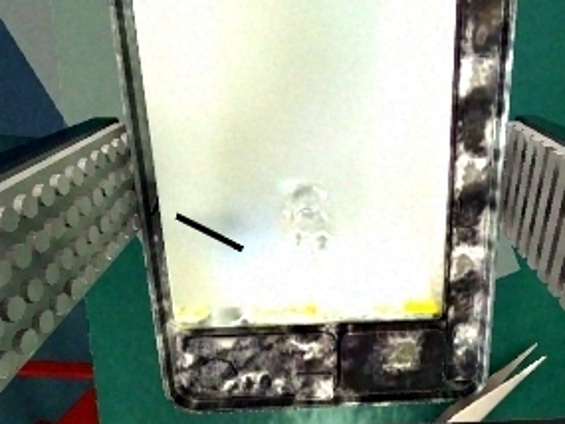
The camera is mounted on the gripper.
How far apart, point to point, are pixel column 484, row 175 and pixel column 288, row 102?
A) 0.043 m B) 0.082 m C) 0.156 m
A)
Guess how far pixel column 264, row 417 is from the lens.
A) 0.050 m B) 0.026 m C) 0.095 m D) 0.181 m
D)
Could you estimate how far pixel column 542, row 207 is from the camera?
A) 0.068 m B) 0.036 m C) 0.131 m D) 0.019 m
A)
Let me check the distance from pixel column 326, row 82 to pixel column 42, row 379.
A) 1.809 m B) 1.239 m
B)
